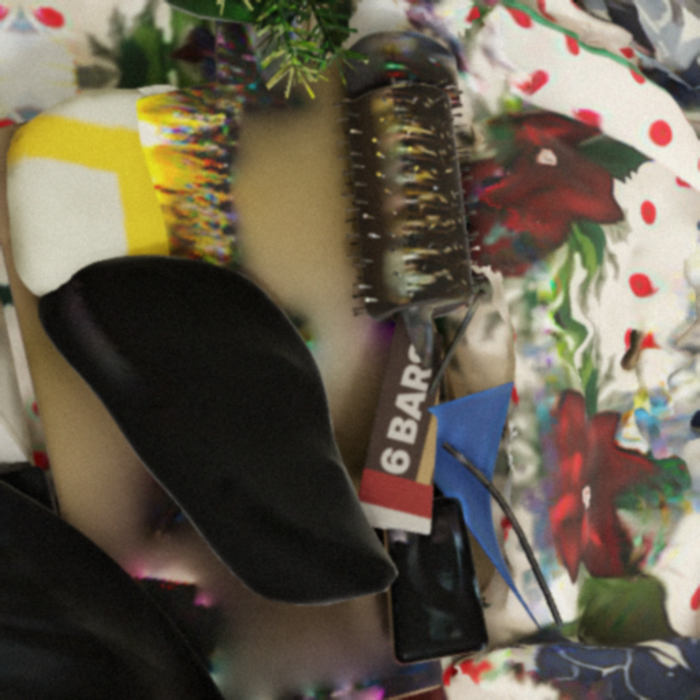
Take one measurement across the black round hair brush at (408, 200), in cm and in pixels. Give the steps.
Physical span ≈ 15.3 cm
Edge pixels: (391, 30), (426, 366)
Apparent span = √((426 − 391)² + (366 − 30)²) = 338 px
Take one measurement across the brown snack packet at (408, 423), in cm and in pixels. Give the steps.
Physical span ≈ 2.9 cm
Edge pixels: (373, 421), (437, 425)
Apparent span = √((437 − 373)² + (425 − 421)²) = 64 px
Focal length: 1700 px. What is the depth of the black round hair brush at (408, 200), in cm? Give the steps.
Distance from the camera = focal length × physical span / apparent span = 1700 × 15.3 / 338 = 77.0 cm
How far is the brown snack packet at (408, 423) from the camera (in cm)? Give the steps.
Distance from the camera = focal length × physical span / apparent span = 1700 × 2.9 / 64 = 77.0 cm
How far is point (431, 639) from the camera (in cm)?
69.2
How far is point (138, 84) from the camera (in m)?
0.82
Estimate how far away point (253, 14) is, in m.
0.74
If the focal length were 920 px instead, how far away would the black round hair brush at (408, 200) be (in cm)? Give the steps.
Distance from the camera = focal length × physical span / apparent span = 920 × 15.3 / 338 = 41.6 cm
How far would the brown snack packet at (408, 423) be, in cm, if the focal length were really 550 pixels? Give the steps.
Distance from the camera = focal length × physical span / apparent span = 550 × 2.9 / 64 = 24.9 cm
